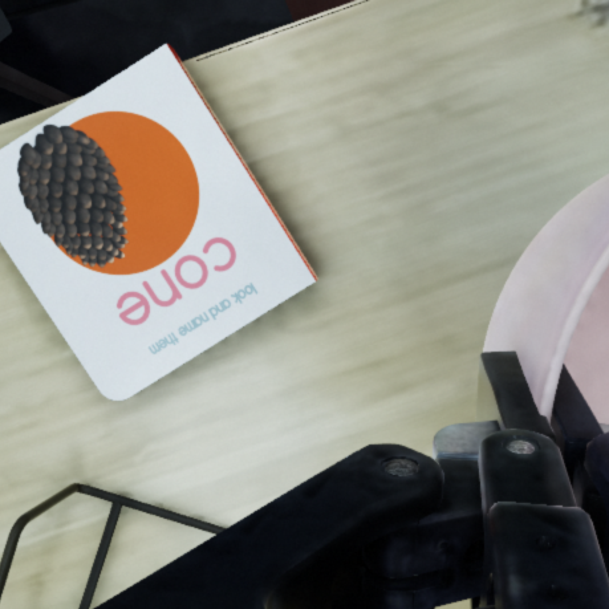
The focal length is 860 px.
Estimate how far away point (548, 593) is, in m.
0.090
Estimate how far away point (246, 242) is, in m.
0.313
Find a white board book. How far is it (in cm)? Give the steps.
Pixel: (150, 291)
Edges: (63, 108), (213, 345)
Size in pixels = √((213 − 63)² + (345 − 108)²) = 280 px
Physical size ≈ 9.9 cm
Distance from the camera = focal length × physical size ÷ size in pixels = 860 × 9.9 ÷ 280 = 30.4 cm
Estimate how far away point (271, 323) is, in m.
0.330
